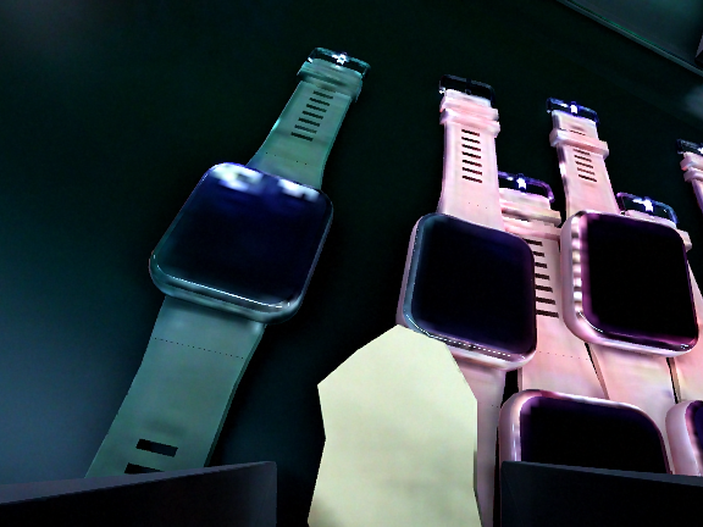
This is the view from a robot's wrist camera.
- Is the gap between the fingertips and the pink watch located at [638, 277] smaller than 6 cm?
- No.
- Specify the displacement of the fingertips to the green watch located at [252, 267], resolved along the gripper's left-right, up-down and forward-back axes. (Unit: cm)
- 3.3 cm left, then 4.5 cm up, then 2.1 cm forward.
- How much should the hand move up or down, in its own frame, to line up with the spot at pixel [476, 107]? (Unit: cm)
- 11.4 cm up.
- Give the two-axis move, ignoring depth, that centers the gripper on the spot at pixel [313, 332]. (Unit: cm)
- 2.0 cm left, then 2.8 cm up.
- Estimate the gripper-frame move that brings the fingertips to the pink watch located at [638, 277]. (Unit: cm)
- 7.6 cm right, then 4.3 cm up, then 4.2 cm forward.
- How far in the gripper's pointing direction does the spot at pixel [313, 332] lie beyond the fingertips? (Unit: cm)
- 2.9 cm.
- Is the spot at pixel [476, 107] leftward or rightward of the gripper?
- Right.
